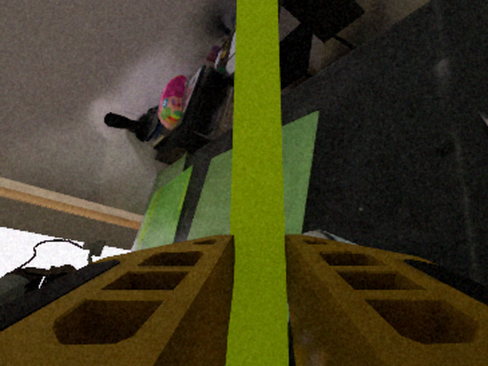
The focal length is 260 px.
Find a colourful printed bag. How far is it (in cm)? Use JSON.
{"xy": [173, 96], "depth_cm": 81.4}
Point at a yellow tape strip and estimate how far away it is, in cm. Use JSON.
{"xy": [262, 132], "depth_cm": 9.4}
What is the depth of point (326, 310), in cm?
4.0
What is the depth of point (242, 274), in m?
0.081
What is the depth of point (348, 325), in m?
0.031
